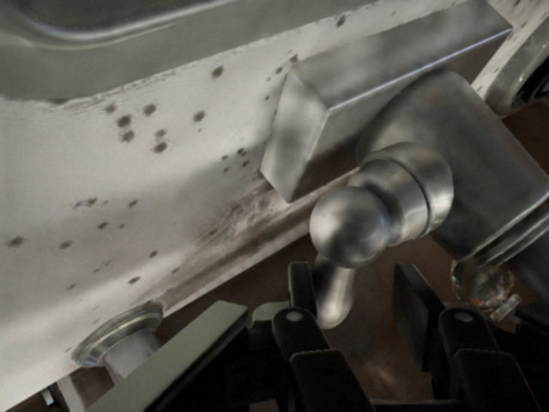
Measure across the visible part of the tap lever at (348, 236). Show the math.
Physical size ≈ 2.3 cm
Endpoints: (314, 206), (374, 259)
Size in the image = √((374 − 314)² + (259 − 206)²) = 80 px
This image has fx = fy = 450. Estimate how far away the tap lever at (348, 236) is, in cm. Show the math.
Depth = focal length × physical size ÷ size in the image = 450 × 2.3 ÷ 80 = 12.9 cm
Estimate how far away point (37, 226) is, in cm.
11.3
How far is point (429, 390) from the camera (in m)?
0.254
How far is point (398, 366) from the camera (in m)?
0.257
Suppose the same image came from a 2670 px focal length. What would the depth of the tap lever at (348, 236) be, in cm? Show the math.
Depth = focal length × physical size ÷ size in the image = 2670 × 2.3 ÷ 80 = 76.8 cm
